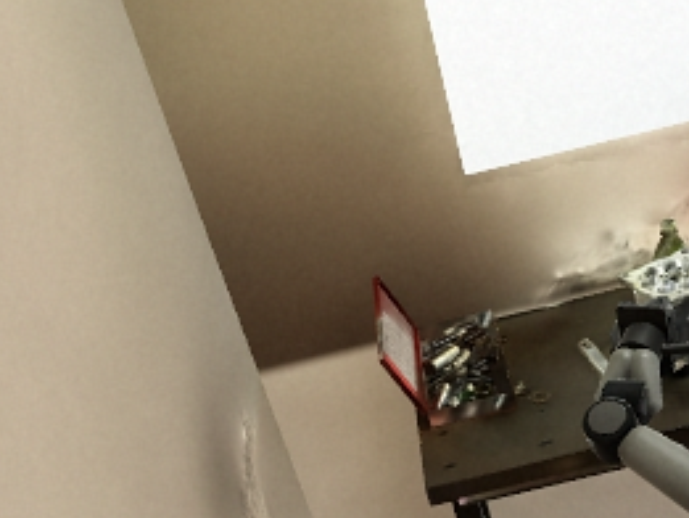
Question: For this image, determine the depth of the spot at <484, 329>.
Answer: Approximately 195 cm.

Question: Could you estimate how far the red box at <415, 344> is from the camera?
Answer: About 191 cm from the camera.

Question: Give me the range from the camera to the spot at <389, 331>.
Answer: Around 182 cm.

Question: What is the depth separation between the spot at <679, 463> and the spot at <682, 289>, the farther of the two?
Answer: Something like 28 cm.

Question: Can you tell how far the spot at <621, 413> is from the camera?
Answer: Around 133 cm.

Question: How far does the spot at <621, 413> sit from the red box at <415, 344>?
Answer: Around 61 cm, point to point.

Question: Give the depth of the spot at <674, 265> relative to the camera.
Answer: Estimated at 163 cm.

